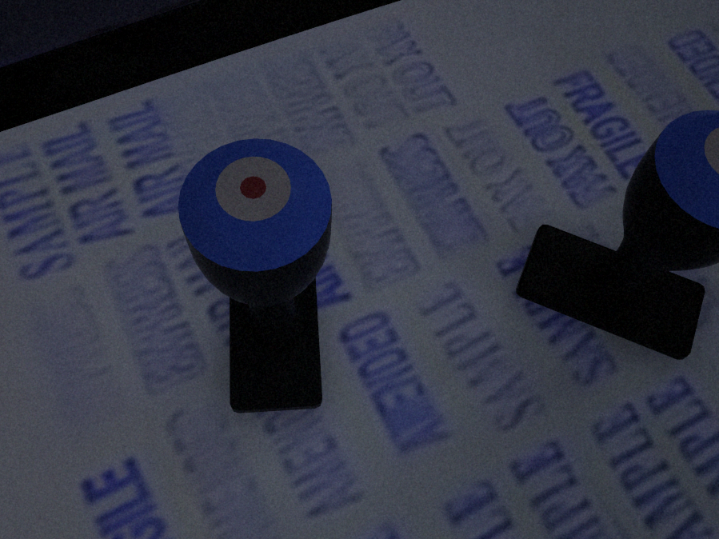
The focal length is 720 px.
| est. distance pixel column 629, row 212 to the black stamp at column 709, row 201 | 1.7 cm |
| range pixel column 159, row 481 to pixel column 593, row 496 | 8.8 cm |
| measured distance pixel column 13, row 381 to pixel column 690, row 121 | 13.7 cm |
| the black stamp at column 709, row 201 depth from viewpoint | 10.9 cm |
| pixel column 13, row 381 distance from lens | 14.8 cm |
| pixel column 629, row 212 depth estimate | 12.4 cm |
